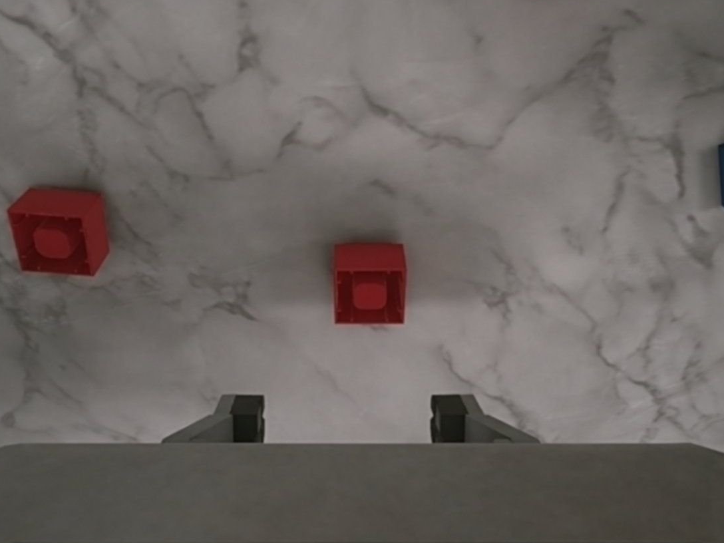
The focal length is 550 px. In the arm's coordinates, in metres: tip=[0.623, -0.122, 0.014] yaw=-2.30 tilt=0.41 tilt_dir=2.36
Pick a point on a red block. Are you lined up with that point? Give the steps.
Red block: at (50, 236)
Going straight down, the gripper lands at: (347, 281)
Gap right in the picture ≈ -0.125 m
Gap up in the picture ≈ 0.035 m
Picture right, in the arm's axes = (cos(yaw), sin(yaw)) = (cos(-2.30), sin(-2.30)) = (-0.666, -0.746)
Picture up, in the arm's axes = (-sin(yaw), cos(yaw)) = (0.746, -0.666)
Move = gap right × picture right + gap up × picture up = -0.125 × (-0.666, -0.746) + 0.035 × (0.746, -0.666) = (0.109, 0.070) m
Target = tip + move = (0.623, -0.122) + (0.109, 0.070) = (0.732, -0.052) m
Length of the move = √(0.109² + 0.070²) = 0.130 m
Lined up (within 0.02 m)? 0.130 ≥ 0.02, so no
